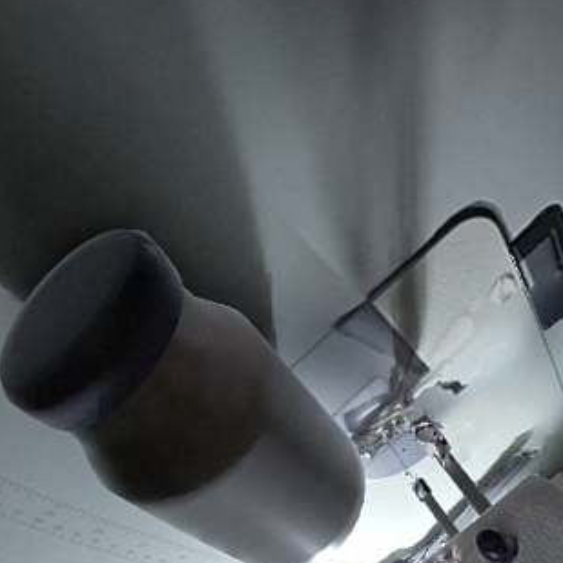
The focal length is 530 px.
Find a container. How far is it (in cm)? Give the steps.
Position in the image: (290, 476)
Opposite edges: (175, 528), (295, 374)
Size in the image = √((295 - 175)² + (528 - 374)²) = 195 px
Physical size ≈ 5.1 cm
Depth = focal length × physical size / size in the image = 530 × 5.1 / 195 = 13.9 cm
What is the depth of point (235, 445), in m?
0.112
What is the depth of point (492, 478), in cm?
31.9
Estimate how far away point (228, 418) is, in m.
0.112
